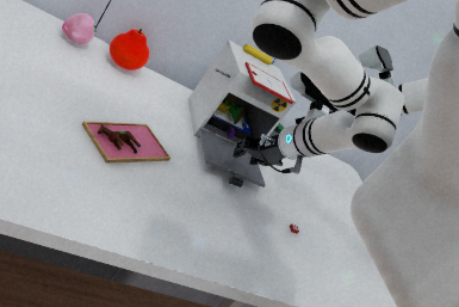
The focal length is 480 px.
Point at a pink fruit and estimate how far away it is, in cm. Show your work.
Location: (79, 35)
Edge pixels: (69, 39), (91, 17)
Span in the image = sqrt((91 - 69)^2 + (39 - 17)^2) = 31 px
Actual span: about 6.3 cm
Depth = focal length * actual span / span in the image = 480 * 6.3 / 31 = 97.5 cm
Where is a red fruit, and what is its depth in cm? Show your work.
Location: (132, 42)
Edge pixels: (122, 32), (136, 70)
Span in the image = sqrt((136 - 122)^2 + (70 - 32)^2) = 40 px
Actual span: about 8.4 cm
Depth = focal length * actual span / span in the image = 480 * 8.4 / 40 = 100.8 cm
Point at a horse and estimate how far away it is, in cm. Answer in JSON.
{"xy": [117, 136], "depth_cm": 79.4}
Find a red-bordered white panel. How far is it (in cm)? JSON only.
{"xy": [266, 83], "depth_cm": 95.3}
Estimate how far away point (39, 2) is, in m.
1.017
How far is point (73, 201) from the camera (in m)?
0.657
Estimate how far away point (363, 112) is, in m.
0.640
